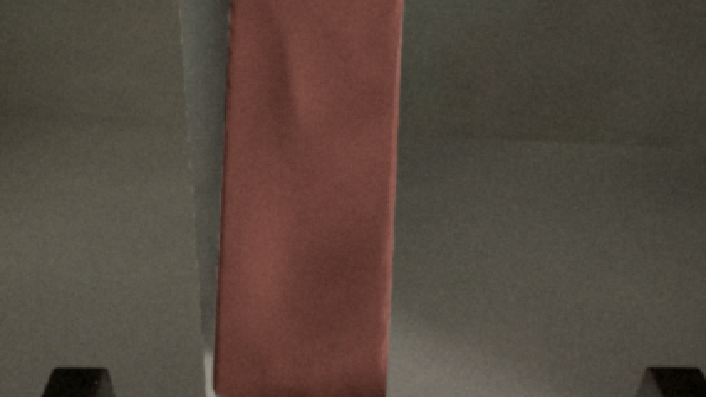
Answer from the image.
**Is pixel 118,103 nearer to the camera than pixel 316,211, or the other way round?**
pixel 316,211

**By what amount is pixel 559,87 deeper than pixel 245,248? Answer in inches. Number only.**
18.3

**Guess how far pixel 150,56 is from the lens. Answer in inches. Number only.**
22.5

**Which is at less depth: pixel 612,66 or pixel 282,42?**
pixel 282,42

